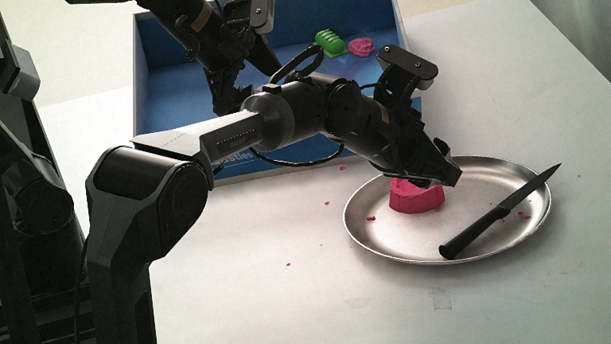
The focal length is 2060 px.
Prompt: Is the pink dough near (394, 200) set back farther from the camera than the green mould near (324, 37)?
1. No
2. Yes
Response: 1

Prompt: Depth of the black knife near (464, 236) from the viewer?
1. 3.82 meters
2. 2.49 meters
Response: 2

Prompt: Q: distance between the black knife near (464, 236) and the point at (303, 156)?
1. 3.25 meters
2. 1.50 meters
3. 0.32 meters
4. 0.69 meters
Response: 3

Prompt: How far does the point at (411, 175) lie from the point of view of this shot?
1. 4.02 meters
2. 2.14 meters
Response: 2

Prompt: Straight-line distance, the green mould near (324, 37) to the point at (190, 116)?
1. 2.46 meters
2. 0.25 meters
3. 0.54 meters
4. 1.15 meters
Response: 2

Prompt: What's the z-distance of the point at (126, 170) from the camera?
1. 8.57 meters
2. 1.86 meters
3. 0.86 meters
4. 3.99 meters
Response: 2

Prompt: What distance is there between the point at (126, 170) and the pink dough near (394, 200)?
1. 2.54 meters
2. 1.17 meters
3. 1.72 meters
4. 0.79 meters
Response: 4

